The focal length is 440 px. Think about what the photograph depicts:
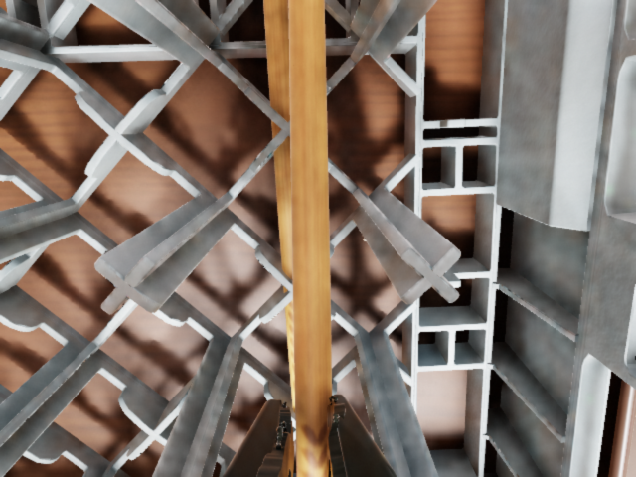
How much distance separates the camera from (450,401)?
19.0 centimetres

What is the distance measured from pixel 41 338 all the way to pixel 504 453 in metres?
0.186

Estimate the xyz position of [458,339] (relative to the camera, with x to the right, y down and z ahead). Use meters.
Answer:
(0.059, 0.042, 0.184)

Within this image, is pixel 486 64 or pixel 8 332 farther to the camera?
pixel 8 332

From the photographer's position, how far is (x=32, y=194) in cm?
14.8

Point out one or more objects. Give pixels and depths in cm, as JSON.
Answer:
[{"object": "wooden chopstick", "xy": [311, 72], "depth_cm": 8.7}]

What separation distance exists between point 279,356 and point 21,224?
0.105 metres

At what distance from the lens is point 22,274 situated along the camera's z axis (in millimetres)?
160

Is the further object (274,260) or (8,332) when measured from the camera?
(8,332)

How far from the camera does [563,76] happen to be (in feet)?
0.361

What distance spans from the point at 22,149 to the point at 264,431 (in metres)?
0.146

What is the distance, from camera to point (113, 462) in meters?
0.174

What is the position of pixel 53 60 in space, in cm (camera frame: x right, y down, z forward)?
(-8.4, -5.7, 14.0)

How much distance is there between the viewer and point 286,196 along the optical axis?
0.142 meters

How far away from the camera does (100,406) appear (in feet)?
0.613

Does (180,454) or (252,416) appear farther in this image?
(252,416)

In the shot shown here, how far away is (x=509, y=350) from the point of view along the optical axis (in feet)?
0.574

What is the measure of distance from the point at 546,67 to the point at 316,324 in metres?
0.092
